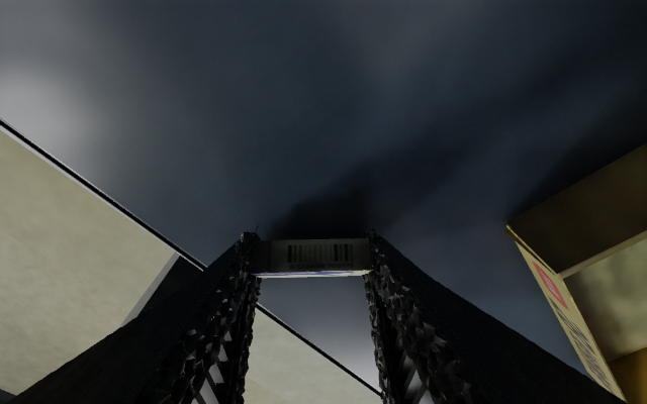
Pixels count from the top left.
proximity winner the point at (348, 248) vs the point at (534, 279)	The point at (348, 248).
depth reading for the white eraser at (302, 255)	0.088 m.
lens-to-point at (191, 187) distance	0.094 m.
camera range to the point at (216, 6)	0.071 m.
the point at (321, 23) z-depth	0.073 m.
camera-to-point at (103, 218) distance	1.077 m.
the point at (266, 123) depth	0.085 m.
